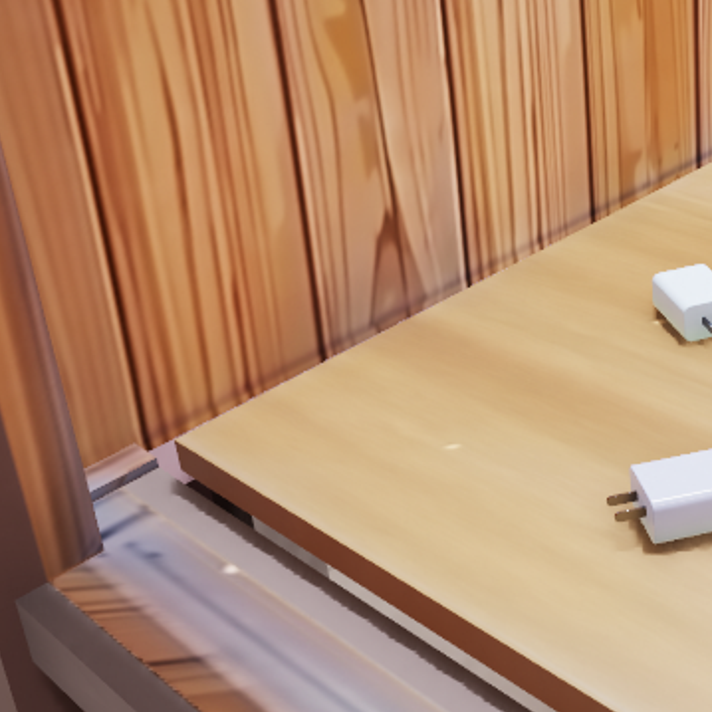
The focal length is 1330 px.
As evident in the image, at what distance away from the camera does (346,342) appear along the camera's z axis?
866 mm

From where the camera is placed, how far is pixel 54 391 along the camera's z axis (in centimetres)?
65.9

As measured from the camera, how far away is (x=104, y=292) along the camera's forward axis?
0.741 meters

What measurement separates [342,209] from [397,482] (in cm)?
22.2

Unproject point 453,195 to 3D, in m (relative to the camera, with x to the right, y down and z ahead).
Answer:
(0.065, -0.108, 0.886)

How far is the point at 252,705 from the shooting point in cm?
59.1

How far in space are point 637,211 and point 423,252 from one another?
0.528 feet

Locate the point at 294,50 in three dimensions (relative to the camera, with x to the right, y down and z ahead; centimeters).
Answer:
(-3.6, -17.7, 76.8)

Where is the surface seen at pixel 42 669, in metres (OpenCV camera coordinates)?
(-0.154, 0.154, 0.694)

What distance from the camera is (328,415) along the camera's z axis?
2.428ft

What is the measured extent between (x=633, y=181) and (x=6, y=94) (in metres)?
0.510

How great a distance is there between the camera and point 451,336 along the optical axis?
799 mm

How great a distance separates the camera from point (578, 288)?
0.830 meters

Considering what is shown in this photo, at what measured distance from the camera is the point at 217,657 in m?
0.622

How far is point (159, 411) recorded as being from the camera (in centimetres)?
79.1
